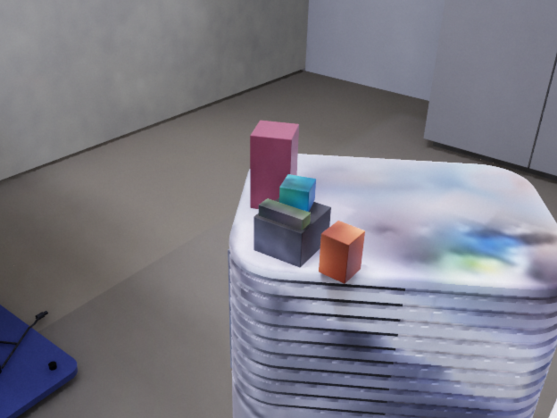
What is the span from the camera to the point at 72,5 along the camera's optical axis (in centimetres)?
194.8

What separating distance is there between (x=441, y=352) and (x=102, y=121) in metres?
1.852

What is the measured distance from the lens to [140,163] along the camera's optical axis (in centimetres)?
211.5

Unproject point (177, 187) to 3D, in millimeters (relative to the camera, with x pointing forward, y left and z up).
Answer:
(1970, 338, 73)

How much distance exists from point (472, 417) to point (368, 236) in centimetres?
23.1

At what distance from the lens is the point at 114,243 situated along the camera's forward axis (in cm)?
167.1

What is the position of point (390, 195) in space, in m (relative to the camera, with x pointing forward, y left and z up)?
(0.705, -0.134, 0.017)

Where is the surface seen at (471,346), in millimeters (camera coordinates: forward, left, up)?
(597, -195, -139)

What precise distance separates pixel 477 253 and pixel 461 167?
0.667ft

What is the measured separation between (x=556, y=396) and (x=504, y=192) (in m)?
0.714

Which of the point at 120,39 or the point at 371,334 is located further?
the point at 120,39

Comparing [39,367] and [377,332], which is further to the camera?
[39,367]

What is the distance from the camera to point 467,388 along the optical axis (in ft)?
2.055

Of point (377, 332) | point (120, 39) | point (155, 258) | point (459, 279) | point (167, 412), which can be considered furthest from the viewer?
point (120, 39)

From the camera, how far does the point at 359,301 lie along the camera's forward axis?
0.581m

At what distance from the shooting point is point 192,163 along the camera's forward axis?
2.131m

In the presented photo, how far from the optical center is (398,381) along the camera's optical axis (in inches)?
24.79

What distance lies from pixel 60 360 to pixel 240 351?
72.8 cm

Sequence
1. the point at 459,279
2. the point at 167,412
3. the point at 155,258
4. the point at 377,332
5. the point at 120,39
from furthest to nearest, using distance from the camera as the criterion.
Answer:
the point at 120,39 → the point at 155,258 → the point at 167,412 → the point at 377,332 → the point at 459,279

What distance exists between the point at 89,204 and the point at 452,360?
4.857ft

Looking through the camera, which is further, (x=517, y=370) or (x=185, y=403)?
(x=185, y=403)

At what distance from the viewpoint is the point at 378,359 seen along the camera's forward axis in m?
0.616

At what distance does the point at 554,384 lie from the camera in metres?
1.250
